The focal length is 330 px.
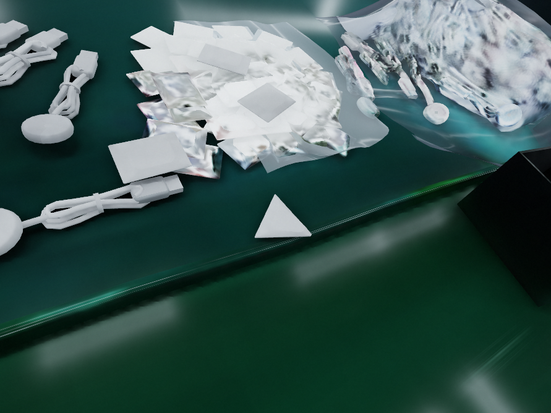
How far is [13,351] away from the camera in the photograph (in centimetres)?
16.5

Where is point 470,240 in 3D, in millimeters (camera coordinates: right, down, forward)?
(176, 31, 293)

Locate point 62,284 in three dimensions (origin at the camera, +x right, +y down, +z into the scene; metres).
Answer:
(-0.111, 0.040, 0.175)

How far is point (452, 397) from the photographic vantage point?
8.16 inches

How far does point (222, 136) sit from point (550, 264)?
10.79 inches

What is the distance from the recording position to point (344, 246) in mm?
253

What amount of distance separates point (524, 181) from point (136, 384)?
1.004 feet

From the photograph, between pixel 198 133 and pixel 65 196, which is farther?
pixel 198 133

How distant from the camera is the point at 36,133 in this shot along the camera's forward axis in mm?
201

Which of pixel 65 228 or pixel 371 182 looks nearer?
pixel 65 228

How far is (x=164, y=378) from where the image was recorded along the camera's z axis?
0.573 feet

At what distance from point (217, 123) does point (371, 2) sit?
0.46 metres

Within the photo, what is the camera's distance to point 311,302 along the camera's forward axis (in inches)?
8.65

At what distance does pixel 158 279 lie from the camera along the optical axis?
0.19 m

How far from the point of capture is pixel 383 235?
0.886 feet

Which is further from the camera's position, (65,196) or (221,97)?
(221,97)

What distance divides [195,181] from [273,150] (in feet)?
0.23

